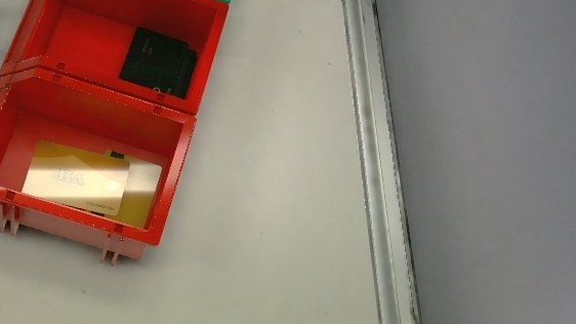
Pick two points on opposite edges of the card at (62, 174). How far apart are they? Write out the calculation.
True size: about 8.6 cm
Edges: (29, 166), (123, 189)
Size in the image = sqrt((123 - 29)^2 + (189 - 166)^2) = 97 px
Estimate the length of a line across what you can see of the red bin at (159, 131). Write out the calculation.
True size: about 13.0 cm
Edges: (47, 231), (94, 85)
Size in the image = sqrt((94 - 47)^2 + (231 - 85)^2) = 153 px
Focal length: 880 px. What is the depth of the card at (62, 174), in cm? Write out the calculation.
Depth = focal length * true size / size in the image = 880 * 8.6 / 97 = 78.0 cm
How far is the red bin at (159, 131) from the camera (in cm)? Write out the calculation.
Depth = focal length * true size / size in the image = 880 * 13.0 / 153 = 74.8 cm
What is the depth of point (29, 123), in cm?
80.1
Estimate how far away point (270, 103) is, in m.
0.872
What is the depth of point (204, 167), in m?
0.825
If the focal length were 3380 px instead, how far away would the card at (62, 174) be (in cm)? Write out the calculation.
Depth = focal length * true size / size in the image = 3380 * 8.6 / 97 = 299.7 cm
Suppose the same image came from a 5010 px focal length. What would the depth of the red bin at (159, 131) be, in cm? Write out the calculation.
Depth = focal length * true size / size in the image = 5010 * 13.0 / 153 = 425.7 cm
